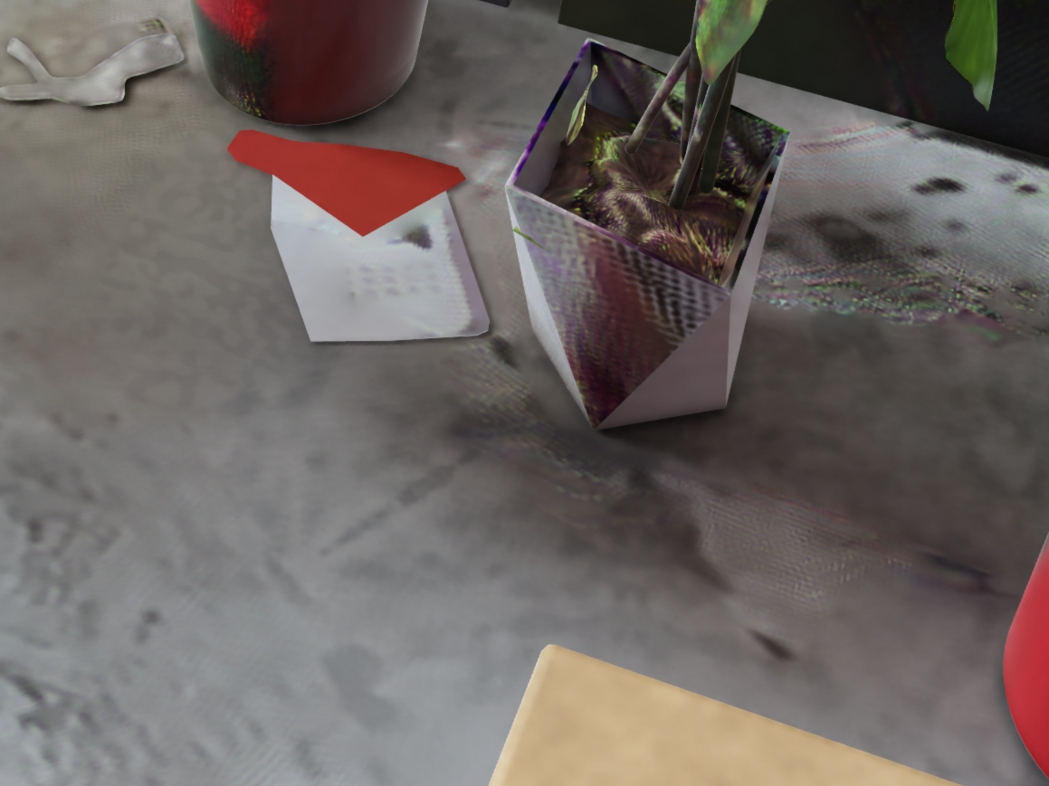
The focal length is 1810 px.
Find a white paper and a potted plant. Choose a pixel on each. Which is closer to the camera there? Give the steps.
White paper: pixel (346, 279), depth ≈ 135.7 cm
Potted plant: pixel (627, 334), depth ≈ 117.6 cm
Depths: 117.6 < 135.7
Answer: potted plant
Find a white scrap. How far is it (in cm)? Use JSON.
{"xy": [84, 87], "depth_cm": 147.2}
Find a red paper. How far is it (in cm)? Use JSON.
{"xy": [353, 188], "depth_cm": 141.8}
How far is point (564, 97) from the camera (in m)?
1.203
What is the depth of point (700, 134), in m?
1.121
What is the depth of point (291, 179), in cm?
142.1
